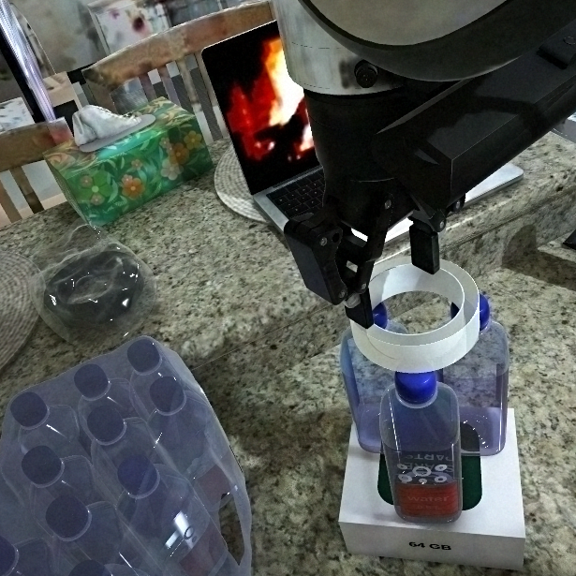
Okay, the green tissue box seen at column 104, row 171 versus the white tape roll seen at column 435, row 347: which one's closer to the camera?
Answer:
The white tape roll
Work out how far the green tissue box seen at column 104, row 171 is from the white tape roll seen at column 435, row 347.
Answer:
About 0.655 meters
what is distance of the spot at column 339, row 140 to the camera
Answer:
About 0.319 meters
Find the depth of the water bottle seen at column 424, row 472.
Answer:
About 0.478 meters
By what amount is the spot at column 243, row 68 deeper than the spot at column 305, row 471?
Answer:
About 0.129 meters
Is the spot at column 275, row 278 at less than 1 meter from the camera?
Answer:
Yes
